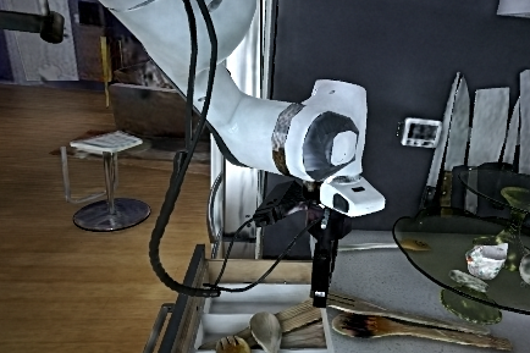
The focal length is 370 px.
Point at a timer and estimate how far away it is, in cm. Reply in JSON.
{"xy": [419, 132], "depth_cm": 78.5}
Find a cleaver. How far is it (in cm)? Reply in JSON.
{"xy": [497, 105], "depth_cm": 79.5}
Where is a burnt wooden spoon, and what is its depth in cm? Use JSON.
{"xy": [348, 323], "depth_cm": 59.3}
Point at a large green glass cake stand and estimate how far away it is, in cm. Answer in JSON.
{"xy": [437, 230], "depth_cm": 68.7}
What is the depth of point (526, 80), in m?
0.781
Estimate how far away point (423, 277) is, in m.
0.737
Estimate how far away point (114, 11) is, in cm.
25.7
